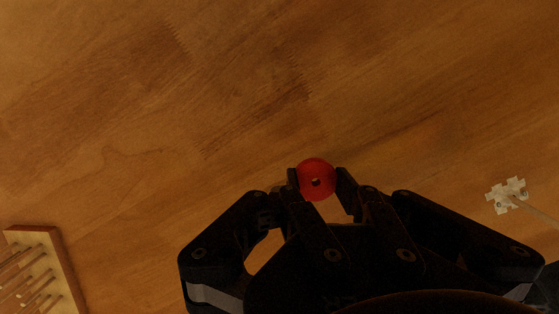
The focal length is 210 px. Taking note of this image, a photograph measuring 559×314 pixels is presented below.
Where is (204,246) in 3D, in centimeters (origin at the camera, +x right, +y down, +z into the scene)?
(-2.9, 3.5, 7.9)

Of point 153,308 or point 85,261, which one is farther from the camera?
point 153,308

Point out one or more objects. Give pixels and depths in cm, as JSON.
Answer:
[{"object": "wooden peg board", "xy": [41, 260], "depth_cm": 25.8}]

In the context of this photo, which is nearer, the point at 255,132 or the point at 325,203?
the point at 255,132

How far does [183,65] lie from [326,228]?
7.72 inches

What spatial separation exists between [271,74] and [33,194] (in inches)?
12.03

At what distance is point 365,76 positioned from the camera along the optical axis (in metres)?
0.202

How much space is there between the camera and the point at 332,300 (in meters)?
0.062

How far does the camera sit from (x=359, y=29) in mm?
189

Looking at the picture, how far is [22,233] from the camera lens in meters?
0.244

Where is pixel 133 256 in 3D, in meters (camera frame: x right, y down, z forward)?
(-0.193, 0.132, 0.272)

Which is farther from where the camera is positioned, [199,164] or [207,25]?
[199,164]

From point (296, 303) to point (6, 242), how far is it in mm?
409

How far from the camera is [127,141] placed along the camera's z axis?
0.721ft

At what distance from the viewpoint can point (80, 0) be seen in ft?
0.582

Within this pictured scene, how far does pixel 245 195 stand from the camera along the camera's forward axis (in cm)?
11.7

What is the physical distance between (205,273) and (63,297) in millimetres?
371

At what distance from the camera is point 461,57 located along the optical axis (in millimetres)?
198
